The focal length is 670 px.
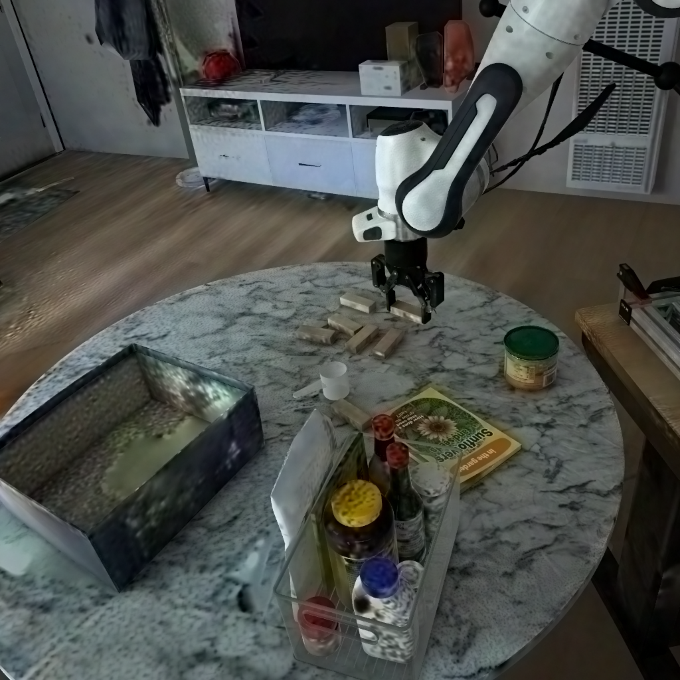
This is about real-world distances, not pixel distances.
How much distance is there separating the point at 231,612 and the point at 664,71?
4.292 ft

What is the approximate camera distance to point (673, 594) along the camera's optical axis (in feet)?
4.065

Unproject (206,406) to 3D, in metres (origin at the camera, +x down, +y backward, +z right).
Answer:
(0.108, -1.088, -0.217)

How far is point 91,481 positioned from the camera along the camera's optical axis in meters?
1.027

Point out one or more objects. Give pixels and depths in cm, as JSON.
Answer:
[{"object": "clear organizer tray", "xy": [311, 648], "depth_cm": 72.8}, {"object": "dark blue open box", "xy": [174, 439], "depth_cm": 108.3}, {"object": "food can", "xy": [532, 341], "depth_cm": 108.2}, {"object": "wooden block", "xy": [352, 416], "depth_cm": 106.1}]

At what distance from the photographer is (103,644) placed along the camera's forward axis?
2.630 ft

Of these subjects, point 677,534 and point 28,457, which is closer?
point 28,457

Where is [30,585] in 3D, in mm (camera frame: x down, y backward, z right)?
(325, -885, -410)

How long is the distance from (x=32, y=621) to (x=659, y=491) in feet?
3.268

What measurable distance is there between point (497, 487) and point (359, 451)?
23.2 centimetres

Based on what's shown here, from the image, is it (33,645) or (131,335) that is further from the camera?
(131,335)

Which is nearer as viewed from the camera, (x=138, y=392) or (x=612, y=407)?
(x=612, y=407)

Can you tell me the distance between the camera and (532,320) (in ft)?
4.091

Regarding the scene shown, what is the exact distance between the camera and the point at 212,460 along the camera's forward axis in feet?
3.124

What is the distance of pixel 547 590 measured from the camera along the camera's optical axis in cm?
79.2

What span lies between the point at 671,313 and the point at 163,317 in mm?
999

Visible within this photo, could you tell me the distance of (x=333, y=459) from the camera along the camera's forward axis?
1011 mm

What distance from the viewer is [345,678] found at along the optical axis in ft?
2.408
